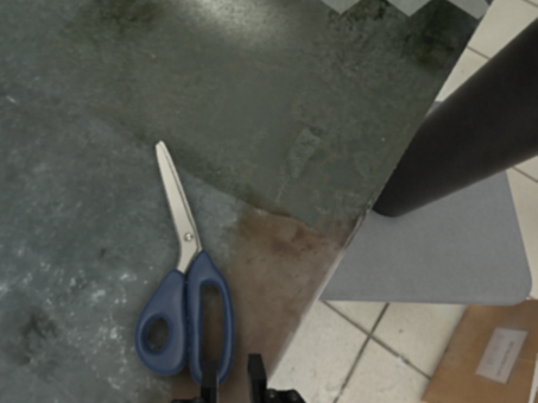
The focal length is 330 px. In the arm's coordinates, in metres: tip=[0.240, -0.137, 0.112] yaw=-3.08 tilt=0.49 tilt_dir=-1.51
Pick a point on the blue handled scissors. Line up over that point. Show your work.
Blue handled scissors: pixel (169, 304)
Where the gripper would land: (231, 358)
Offset right in the picture ≈ -0.040 m
Offset up in the picture ≈ 0.034 m
Picture right, in the arm's axes = (cos(yaw), sin(yaw)) = (cos(-3.08), sin(-3.08)) = (-0.998, -0.062)
Picture up, in the arm's axes = (-sin(yaw), cos(yaw)) = (0.062, -0.998)
Move = offset right · picture right + offset up · picture up = -0.040 · (-0.998, -0.062) + 0.034 · (0.062, -0.998) = (0.042, -0.031) m
Goal = tip + move = (0.240, -0.137) + (0.042, -0.031) = (0.282, -0.168) m
Distance to move = √(0.042² + (-0.031)²) = 0.052 m
Lined up before the move (within 0.02 m)? 0.052 ≥ 0.02, so no
